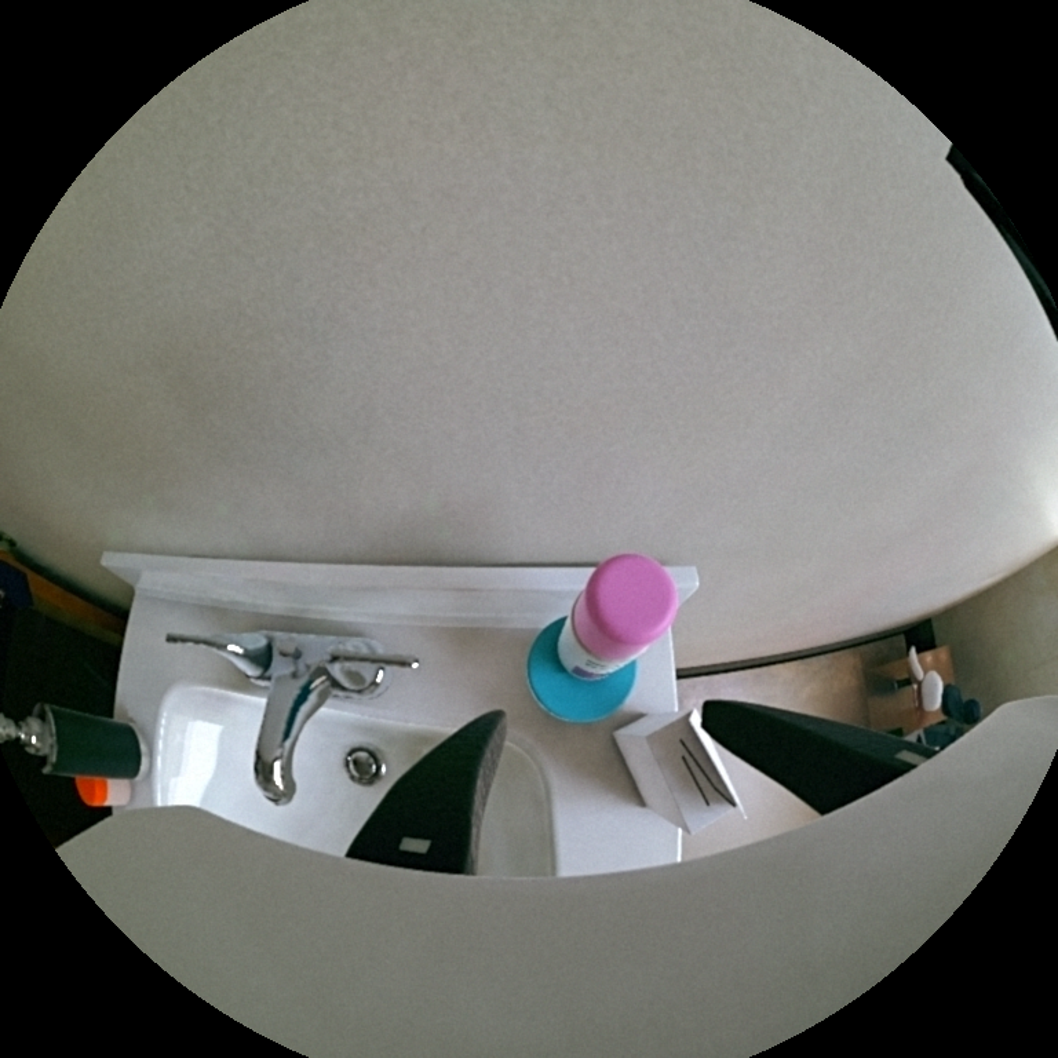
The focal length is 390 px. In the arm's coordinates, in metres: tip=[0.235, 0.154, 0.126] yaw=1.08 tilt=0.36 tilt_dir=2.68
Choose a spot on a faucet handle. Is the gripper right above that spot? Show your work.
Faucet handle: at (350, 659)
Going straight down, the gripper lands at: (569, 723)
Error right in the image ≈ -0.147 m
Error up in the image ≈ 0.035 m
Image right, in the arm's axes = (cos(yaw), sin(yaw)) = (cos(1.08), sin(1.08)) = (0.471, 0.882)
Image up, in the arm's axes = (-sin(yaw), cos(yaw)) = (-0.882, 0.471)
Move = error right × image right + error up × image up = -0.147 × (0.471, 0.882) + 0.035 × (-0.882, 0.471) = (-0.100, -0.113) m
New position = tip + move = (0.235, 0.154) + (-0.100, -0.113) = (0.135, 0.041) m
Distance to move = √((-0.100)² + (-0.113)²) = 0.151 m
Lined up (within 0.02 m)? 0.151 ≥ 0.02, so no
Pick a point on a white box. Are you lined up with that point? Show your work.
White box: at (657, 765)
Going straight down, the gripper lands at: (569, 723)
Error right in the image ≈ 0.041 m
Error up in the image ≈ -0.028 m
Image right, in the arm's axes = (cos(yaw), sin(yaw)) = (cos(1.08), sin(1.08)) = (0.471, 0.882)
Image up, in the arm's axes = (-sin(yaw), cos(yaw)) = (-0.882, 0.471)
Move = error right × image right + error up × image up = 0.041 × (0.471, 0.882) + (-0.028) × (-0.882, 0.471) = (0.044, 0.023) m
New position = tip + move = (0.235, 0.154) + (0.044, 0.023) = (0.279, 0.177) m
Distance to move = √(0.044² + 0.023²) = 0.050 m
Lined up (within 0.02 m)? 0.050 ≥ 0.02, so no
